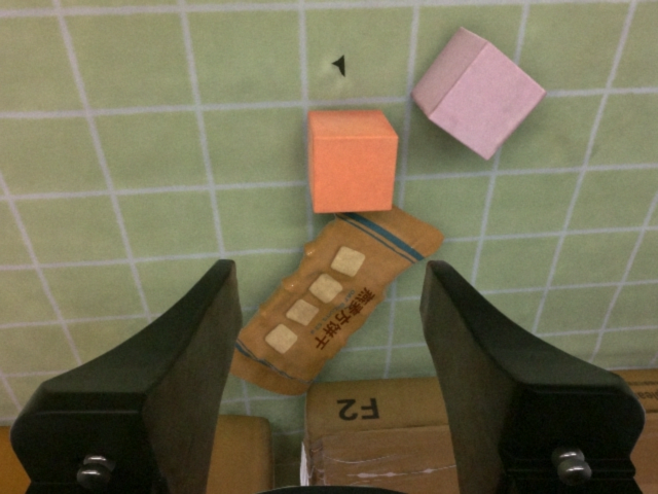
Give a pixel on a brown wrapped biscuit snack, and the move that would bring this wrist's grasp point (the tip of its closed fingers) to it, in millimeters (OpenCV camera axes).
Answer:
(292, 320), offset (-21, 28, 117)

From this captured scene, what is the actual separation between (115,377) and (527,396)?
7.3 centimetres

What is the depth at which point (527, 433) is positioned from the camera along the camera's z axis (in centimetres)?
8.4

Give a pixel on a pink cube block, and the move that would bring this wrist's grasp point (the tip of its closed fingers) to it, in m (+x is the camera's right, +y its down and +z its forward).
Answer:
(465, 94), offset (0.052, -0.072, 0.035)

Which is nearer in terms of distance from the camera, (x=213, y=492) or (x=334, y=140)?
(x=334, y=140)

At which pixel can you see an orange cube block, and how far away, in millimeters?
(349, 174), 200 millimeters

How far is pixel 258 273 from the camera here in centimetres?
26.8

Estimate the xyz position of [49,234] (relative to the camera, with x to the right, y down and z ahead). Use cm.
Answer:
(-14.1, -0.6, 24.2)

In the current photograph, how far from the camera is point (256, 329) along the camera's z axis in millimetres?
271

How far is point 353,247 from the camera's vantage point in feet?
0.794

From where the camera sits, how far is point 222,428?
0.318m

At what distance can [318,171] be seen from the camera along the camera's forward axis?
0.199m

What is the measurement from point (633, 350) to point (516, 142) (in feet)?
0.635

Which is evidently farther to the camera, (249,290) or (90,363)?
(249,290)

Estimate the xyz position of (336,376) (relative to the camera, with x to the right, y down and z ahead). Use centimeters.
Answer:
(0.5, 8.5, 31.8)

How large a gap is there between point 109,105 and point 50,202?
0.060 metres

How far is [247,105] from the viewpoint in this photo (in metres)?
0.215

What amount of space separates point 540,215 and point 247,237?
16.0 centimetres

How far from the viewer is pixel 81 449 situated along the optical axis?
0.082m
